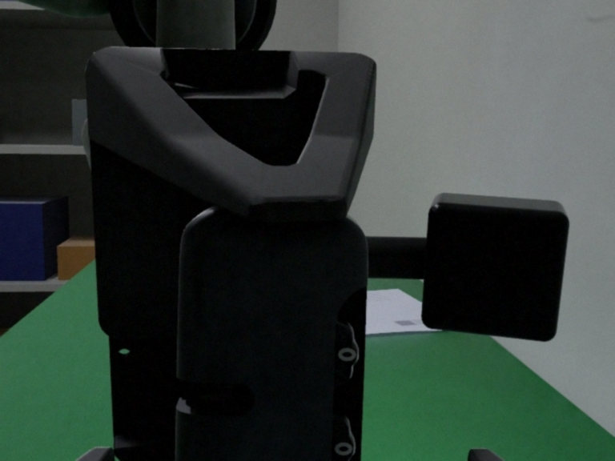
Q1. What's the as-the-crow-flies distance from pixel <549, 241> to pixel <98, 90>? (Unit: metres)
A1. roughly 0.136 m

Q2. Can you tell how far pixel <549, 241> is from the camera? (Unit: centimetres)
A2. roughly 21.9 cm

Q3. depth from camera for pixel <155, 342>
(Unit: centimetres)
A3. roughly 21.1 cm

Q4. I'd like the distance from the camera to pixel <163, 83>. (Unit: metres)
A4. roughly 0.151 m

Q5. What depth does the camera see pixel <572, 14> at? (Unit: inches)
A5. roughly 31.8 in

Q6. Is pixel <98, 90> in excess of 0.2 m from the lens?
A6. no

